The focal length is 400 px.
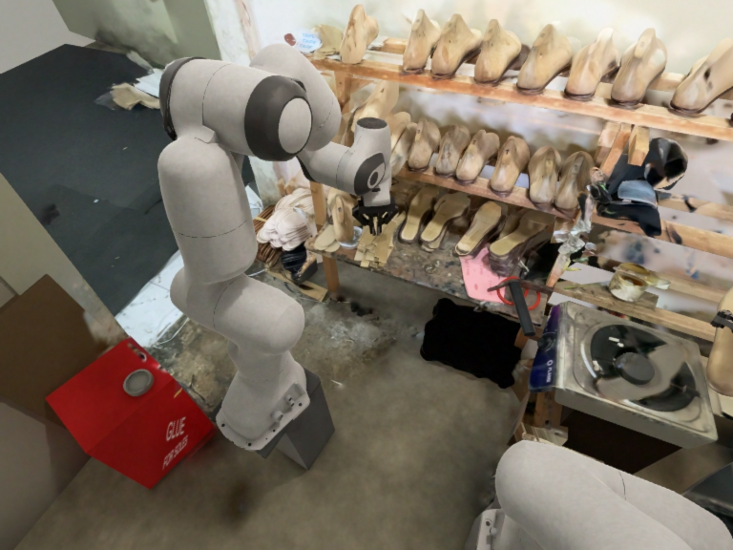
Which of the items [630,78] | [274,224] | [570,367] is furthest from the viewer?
[274,224]

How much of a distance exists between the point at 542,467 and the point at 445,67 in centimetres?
75.2

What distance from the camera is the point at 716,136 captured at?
719 millimetres

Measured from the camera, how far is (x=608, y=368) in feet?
3.146

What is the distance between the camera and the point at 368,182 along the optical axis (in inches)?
34.70

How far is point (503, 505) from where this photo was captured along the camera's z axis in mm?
497

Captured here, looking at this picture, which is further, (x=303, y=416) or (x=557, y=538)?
(x=303, y=416)

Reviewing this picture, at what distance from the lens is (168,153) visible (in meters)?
0.492

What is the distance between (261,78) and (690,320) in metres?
1.159

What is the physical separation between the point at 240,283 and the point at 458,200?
2.782 feet

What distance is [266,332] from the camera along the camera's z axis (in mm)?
633

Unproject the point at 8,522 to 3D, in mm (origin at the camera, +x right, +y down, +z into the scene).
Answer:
(-950, 656, 1072)

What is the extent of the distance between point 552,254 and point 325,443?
886 mm

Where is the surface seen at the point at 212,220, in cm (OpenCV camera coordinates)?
(-19.9, -7.1, 52.3)

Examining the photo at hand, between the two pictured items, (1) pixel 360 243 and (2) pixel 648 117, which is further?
(1) pixel 360 243

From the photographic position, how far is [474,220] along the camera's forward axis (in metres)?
1.217

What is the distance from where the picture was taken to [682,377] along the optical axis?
941 mm
